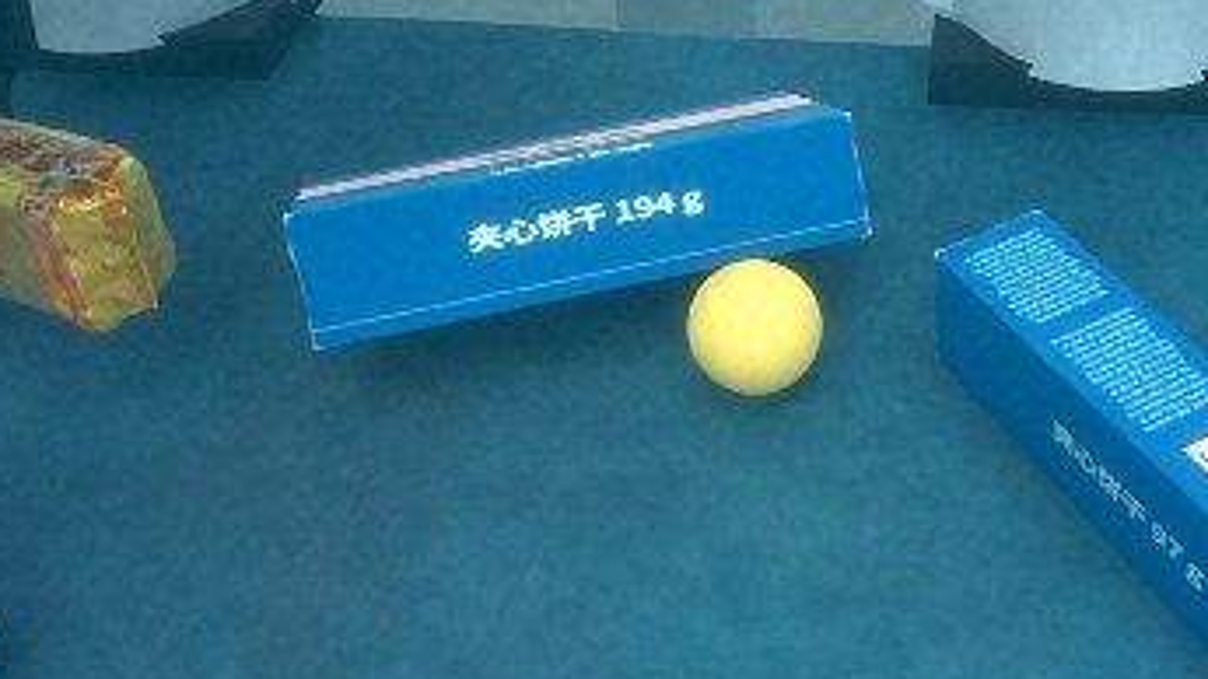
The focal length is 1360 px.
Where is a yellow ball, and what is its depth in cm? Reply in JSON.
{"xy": [737, 344], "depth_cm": 48.2}
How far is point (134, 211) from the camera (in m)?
0.471
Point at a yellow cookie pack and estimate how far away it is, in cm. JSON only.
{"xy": [57, 257], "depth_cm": 45.4}
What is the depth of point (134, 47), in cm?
67.0
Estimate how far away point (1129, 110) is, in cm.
63.0
